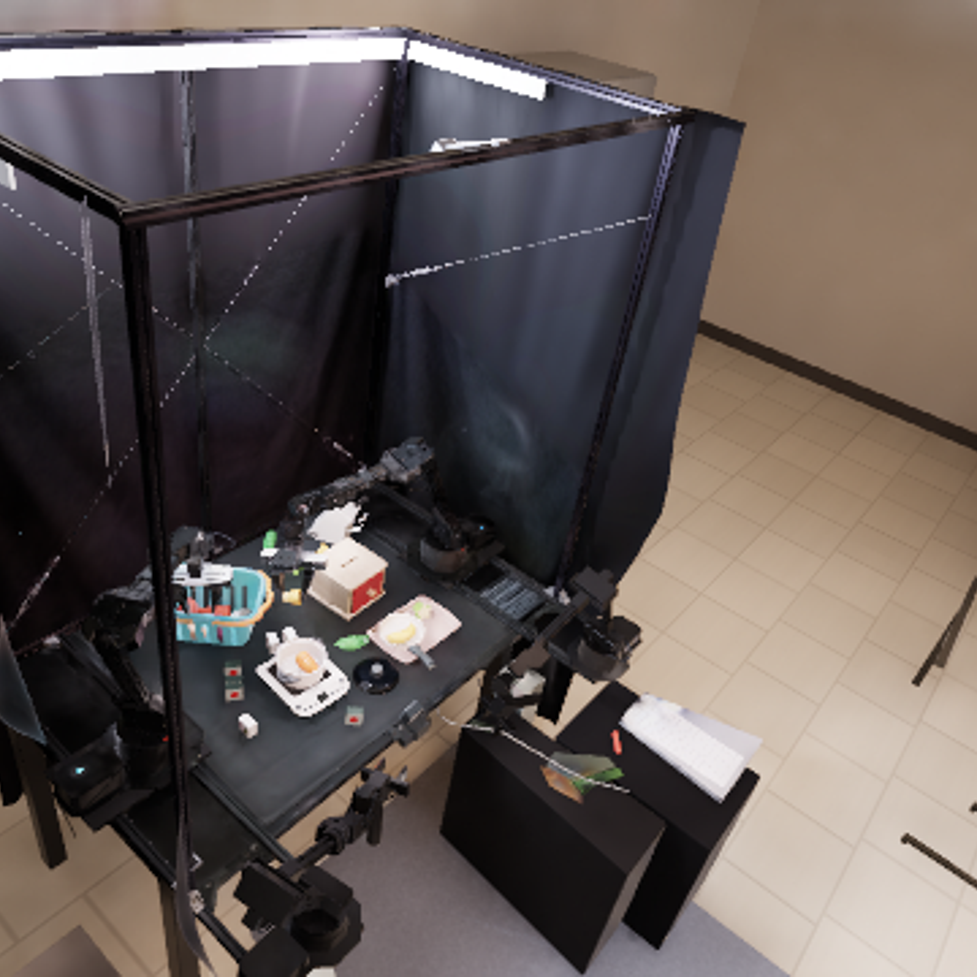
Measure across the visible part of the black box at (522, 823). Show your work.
Real size ~ 56.6 cm
Endpoints: (453, 773), (629, 902)
Apparent size = sqrt((629 - 453)**2 + (902 - 773)**2) = 218 px
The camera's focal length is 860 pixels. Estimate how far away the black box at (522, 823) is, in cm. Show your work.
Distance from the camera = focal length * real size / apparent size = 860 * 56.6 / 218 = 223.3 cm
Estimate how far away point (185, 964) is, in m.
1.895
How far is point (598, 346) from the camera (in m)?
2.015
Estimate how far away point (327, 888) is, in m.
1.511
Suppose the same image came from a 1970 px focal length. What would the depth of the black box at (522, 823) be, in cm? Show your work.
Distance from the camera = focal length * real size / apparent size = 1970 * 56.6 / 218 = 511.5 cm
